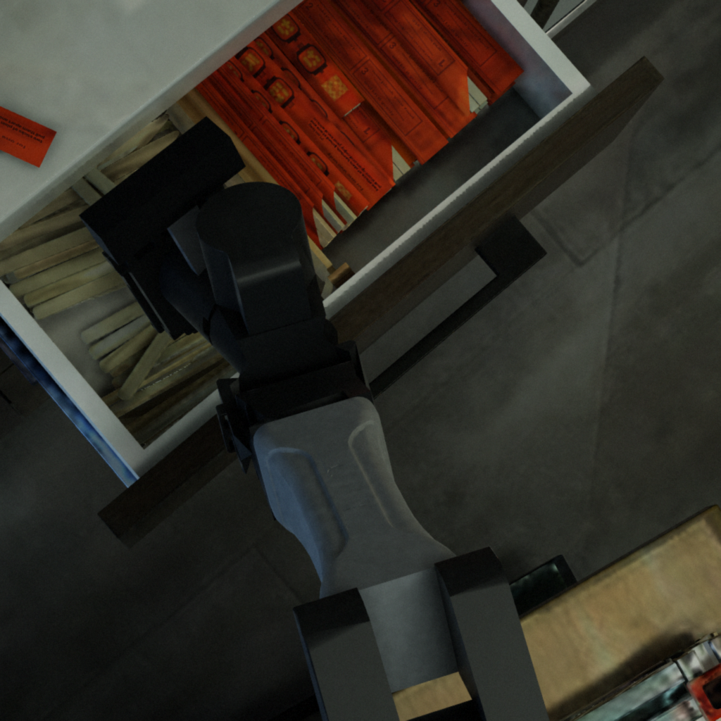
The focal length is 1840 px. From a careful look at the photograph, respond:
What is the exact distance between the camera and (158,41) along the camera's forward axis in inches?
42.79

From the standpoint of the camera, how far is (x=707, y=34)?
6.657 feet

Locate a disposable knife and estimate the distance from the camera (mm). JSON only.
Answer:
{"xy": [140, 327], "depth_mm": 1208}

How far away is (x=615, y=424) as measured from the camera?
6.424 feet

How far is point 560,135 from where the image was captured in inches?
45.12

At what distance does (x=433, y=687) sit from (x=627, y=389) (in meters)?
0.83

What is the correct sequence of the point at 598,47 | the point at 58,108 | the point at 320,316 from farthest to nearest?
the point at 598,47 → the point at 58,108 → the point at 320,316

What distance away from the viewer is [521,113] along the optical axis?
4.120 feet

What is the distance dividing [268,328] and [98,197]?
0.843 ft

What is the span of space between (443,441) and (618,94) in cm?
83.0

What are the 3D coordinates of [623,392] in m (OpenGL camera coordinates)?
(0.281, -0.034, -1.964)

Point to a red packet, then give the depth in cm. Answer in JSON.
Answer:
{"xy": [35, 141], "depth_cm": 106.9}

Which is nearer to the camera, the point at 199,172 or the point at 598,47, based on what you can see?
the point at 199,172

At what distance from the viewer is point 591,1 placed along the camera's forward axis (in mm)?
1850

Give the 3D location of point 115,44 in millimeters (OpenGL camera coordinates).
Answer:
(-145, 186, -1085)

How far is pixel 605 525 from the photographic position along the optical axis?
1.94m

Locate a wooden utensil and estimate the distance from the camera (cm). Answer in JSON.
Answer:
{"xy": [15, 263], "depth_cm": 118.9}

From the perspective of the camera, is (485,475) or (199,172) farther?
(485,475)

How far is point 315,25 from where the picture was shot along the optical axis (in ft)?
4.01

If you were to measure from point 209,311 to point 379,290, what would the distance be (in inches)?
4.98
